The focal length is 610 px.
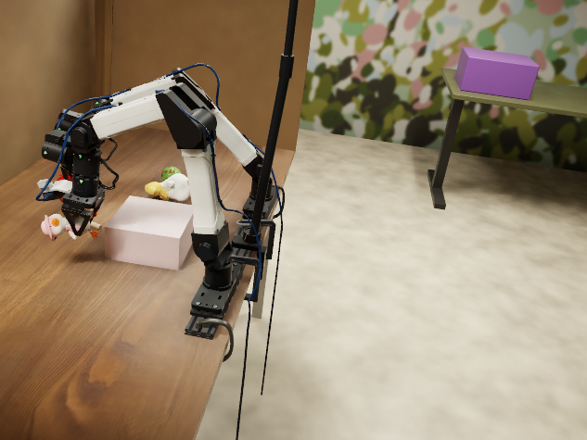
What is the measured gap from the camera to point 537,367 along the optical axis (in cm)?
253.9

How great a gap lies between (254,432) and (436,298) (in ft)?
4.10

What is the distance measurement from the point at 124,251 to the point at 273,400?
95.4 centimetres

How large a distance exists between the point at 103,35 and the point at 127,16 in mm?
123

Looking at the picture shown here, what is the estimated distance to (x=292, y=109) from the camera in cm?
228.6

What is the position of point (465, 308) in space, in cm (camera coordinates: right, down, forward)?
(81.4, 41.6, 287.4)

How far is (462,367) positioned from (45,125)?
6.009 ft

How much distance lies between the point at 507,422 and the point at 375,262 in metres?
1.12

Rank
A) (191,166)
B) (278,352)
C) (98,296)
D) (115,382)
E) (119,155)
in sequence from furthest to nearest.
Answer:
(278,352), (119,155), (98,296), (191,166), (115,382)

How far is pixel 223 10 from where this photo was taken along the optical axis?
2162mm

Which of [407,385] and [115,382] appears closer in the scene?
[115,382]

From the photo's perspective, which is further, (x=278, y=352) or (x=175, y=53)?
(x=278, y=352)

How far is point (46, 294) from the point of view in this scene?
1352 mm

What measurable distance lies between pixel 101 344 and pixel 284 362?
123.1 cm

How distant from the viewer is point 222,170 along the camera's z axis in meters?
2.10

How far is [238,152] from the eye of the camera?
172.8 cm

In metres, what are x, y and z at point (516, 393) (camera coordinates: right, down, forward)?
(0.873, 0.678, 2.377)

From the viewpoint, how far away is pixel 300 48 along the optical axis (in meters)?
2.18

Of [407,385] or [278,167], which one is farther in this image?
[407,385]

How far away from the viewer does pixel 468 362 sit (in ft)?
8.23

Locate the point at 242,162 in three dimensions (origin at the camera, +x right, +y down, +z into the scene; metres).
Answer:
(-0.147, -0.165, 1.739)

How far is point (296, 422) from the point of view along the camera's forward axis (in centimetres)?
209.1

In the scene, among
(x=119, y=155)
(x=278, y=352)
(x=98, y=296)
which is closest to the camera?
(x=98, y=296)
